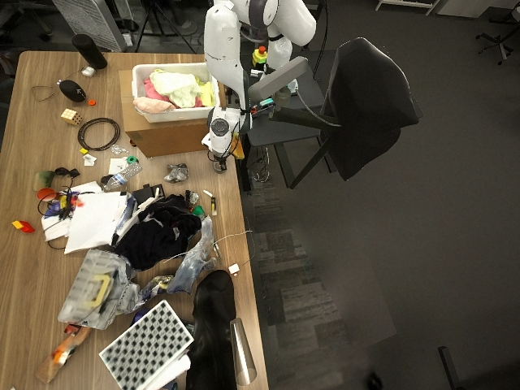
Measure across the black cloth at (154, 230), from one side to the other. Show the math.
Real size ~ 29.5 cm
Opposite edges: (137, 217), (185, 254)
Size in the image = sqrt((185 - 137)**2 + (254 - 217)**2) = 61 px
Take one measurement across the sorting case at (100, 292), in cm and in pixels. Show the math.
Real size ~ 21.6 cm
Opposite edges: (74, 281), (120, 302)
Size in the image = sqrt((120 - 74)**2 + (302 - 281)**2) = 51 px
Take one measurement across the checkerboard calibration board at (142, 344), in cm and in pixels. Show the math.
Real size ~ 21.3 cm
Opposite edges: (129, 328), (164, 369)
Size in the image = sqrt((164 - 129)**2 + (369 - 328)**2) = 54 px
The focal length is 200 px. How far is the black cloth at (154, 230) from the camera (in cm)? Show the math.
Depth = focal length * real size / size in the image = 200 * 29.5 / 61 = 96.7 cm
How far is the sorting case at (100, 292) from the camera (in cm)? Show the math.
Depth = focal length * real size / size in the image = 200 * 21.6 / 51 = 84.7 cm
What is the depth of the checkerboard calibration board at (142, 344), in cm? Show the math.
Depth = focal length * real size / size in the image = 200 * 21.3 / 54 = 78.9 cm
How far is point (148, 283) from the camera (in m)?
0.927
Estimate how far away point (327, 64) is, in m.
1.296
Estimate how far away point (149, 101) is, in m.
0.807
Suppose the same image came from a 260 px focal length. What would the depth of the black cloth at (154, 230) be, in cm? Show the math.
Depth = focal length * real size / size in the image = 260 * 29.5 / 61 = 125.7 cm
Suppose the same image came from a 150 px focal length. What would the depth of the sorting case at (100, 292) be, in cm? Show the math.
Depth = focal length * real size / size in the image = 150 * 21.6 / 51 = 63.5 cm
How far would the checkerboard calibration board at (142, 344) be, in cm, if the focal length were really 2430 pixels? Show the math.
Depth = focal length * real size / size in the image = 2430 * 21.3 / 54 = 958.5 cm
